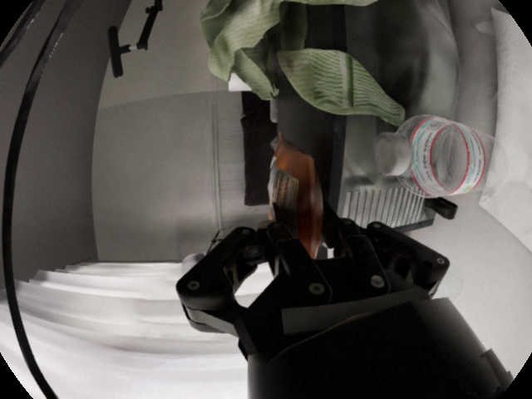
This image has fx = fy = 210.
Q1. Left or right of the gripper: the green towel near [246, 51]?
A1. Left.

Q2. find the forward offset of the green towel near [246, 51] from the fingertips along the tool axis
Answer in inches. No need to be exact.
A2. 1 in.

Q3. To point directly at the green towel near [246, 51], which way does the arm need to shift in the wrist camera view, upward or downward?
A3. Up.

